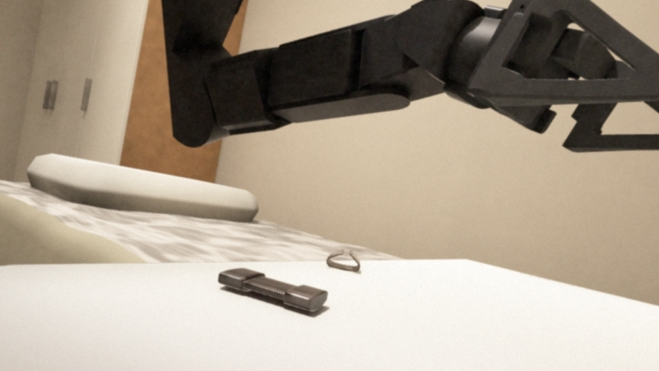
Query: How much distance lies between the surface at [326, 163] and the dark strap link seen at [266, 287], point to point (feet)? Answer in JSON.
Result: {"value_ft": 5.2}
Query: How much distance lies between the surface at [478, 114] and the surface at [295, 175], point to point (feet)? Answer in JSON.
Result: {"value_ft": 2.6}
Query: How much distance lies between the surface at [564, 23] and the surface at [321, 207], point to point (feet)? Answer in JSON.
Result: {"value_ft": 4.7}
Query: How much distance lies between the surface at [595, 228] and the surface at [550, 16], point to point (feet)? Answer in JSON.
Result: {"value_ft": 3.6}
Query: Find which of the dark strap link seen at [266, 287] and the surface at [595, 228] lies farther from the camera. Answer in JSON.
Result: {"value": "surface at [595, 228]"}
Query: Say the depth of the surface at [550, 16]. Use feet. Answer in JSON.
Result: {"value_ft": 0.7}
Query: Check the photo: how much farther is the surface at [295, 175] than the surface at [478, 114] (feet)? Answer in JSON.
Result: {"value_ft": 1.4}
